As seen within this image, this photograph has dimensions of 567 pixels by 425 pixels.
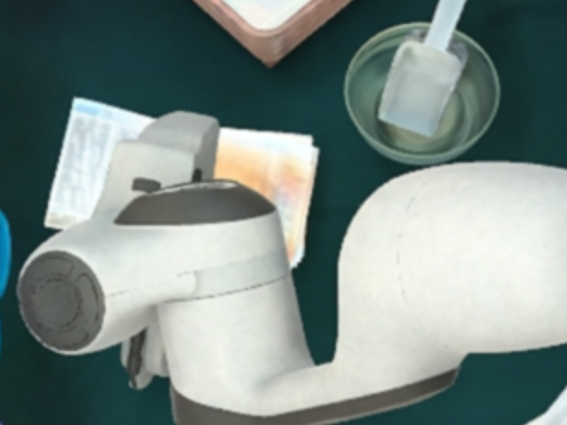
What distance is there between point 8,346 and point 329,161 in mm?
307

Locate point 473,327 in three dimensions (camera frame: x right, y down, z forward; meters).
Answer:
(0.105, 0.064, 1.149)

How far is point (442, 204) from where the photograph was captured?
115.6cm

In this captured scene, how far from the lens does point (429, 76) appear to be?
5.536 feet

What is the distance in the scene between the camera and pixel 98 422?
162.0 cm

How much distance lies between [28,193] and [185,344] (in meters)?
0.37

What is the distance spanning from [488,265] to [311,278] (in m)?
0.56

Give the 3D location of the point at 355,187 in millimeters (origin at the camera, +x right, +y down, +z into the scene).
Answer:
(59, -21, 1706)

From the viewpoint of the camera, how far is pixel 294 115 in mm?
1736

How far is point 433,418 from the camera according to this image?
1617 millimetres

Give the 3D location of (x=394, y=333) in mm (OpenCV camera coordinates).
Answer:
(64, 70, 1204)

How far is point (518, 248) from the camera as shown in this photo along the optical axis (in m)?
1.11

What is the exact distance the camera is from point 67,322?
136.6cm

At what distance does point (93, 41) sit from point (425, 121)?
0.30m

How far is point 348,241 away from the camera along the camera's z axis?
1218mm

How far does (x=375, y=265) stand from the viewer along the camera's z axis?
118.8 cm
